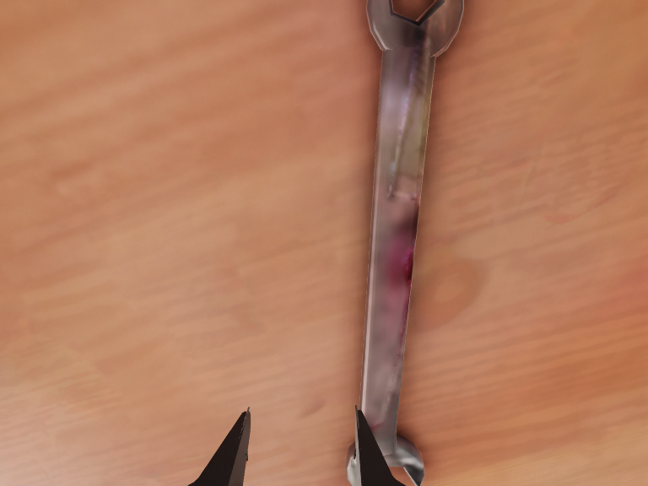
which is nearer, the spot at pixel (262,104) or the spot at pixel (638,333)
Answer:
spot at pixel (262,104)
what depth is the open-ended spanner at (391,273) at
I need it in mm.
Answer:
141
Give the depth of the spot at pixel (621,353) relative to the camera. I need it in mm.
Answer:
163
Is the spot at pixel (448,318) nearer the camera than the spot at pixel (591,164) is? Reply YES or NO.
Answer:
NO
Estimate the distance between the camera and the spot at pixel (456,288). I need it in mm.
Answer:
153
